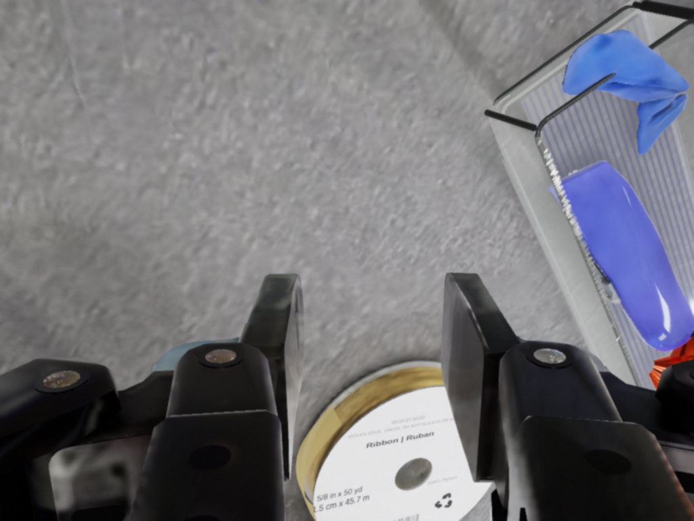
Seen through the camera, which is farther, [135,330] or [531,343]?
[135,330]

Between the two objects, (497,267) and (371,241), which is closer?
(371,241)

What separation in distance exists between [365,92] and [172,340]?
12.2 cm

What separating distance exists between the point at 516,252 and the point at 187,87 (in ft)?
0.53

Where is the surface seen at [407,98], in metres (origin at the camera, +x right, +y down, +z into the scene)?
(0.023, -0.061, 0.250)

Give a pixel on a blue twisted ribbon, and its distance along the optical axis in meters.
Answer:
[648,74], 0.238 meters

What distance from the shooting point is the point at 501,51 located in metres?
0.26

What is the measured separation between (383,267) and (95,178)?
4.70 inches

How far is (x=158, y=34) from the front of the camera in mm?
214

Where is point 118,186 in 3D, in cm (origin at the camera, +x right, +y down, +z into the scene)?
(-7.9, -2.6, 23.1)

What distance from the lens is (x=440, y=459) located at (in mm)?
316

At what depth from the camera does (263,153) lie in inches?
9.51

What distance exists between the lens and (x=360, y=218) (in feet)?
0.88

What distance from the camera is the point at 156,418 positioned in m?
0.08

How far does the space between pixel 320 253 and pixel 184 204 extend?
0.194 ft

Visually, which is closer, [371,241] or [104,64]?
[104,64]

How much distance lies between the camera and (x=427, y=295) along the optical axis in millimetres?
297

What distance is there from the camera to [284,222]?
0.26 metres
